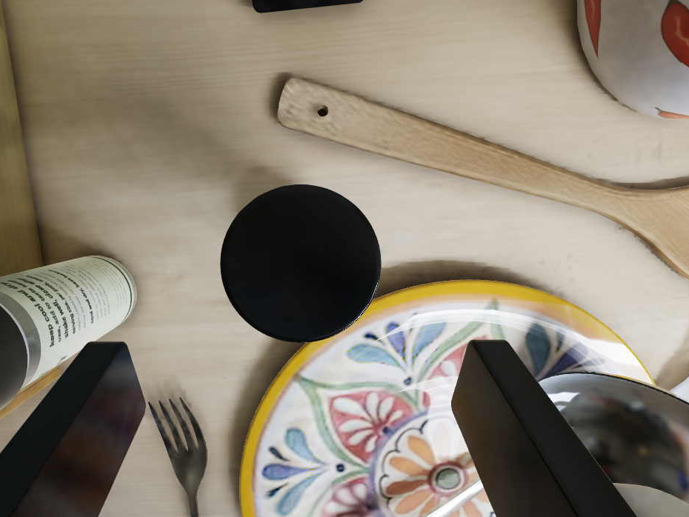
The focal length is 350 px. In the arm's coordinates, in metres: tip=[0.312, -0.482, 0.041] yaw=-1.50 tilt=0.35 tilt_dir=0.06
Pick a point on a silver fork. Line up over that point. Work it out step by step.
Silver fork: pixel (184, 470)
Going straight down, the gripper lands at: (300, 311)
Error right in the picture ≈ -0.078 m
Error up in the picture ≈ -0.142 m
Picture right, in the arm's axes = (cos(yaw), sin(yaw)) = (cos(-1.50), sin(-1.50)) = (0.071, -0.997)
Picture up, in the arm's axes = (-sin(yaw), cos(yaw)) = (0.997, 0.071)
Move = error right · picture right + error up · picture up = -0.078 · (0.071, -0.997) + (-0.142) · (0.997, 0.071) = (-0.147, 0.068) m
Target = tip + move = (0.312, -0.482) + (-0.147, 0.068) = (0.165, -0.414) m
Length of the move = √((-0.147)² + 0.068²) = 0.162 m
Already lined up (within 0.02 m)? 0.162 ≥ 0.02, so no
